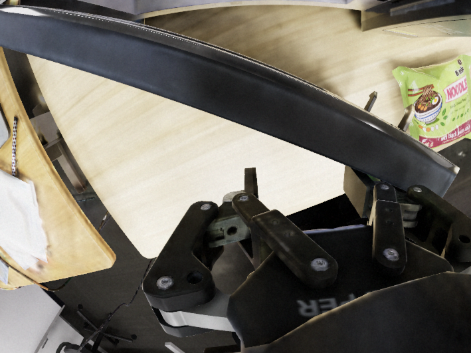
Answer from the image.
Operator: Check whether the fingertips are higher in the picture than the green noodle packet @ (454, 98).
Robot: no
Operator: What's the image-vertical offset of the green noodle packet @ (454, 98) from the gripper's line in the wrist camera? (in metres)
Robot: up 0.055 m
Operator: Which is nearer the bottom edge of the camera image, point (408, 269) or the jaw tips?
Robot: point (408, 269)
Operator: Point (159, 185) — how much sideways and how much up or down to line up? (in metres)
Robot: left 0.196 m, down 0.126 m
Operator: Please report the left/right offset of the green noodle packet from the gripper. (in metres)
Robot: right 0.290 m
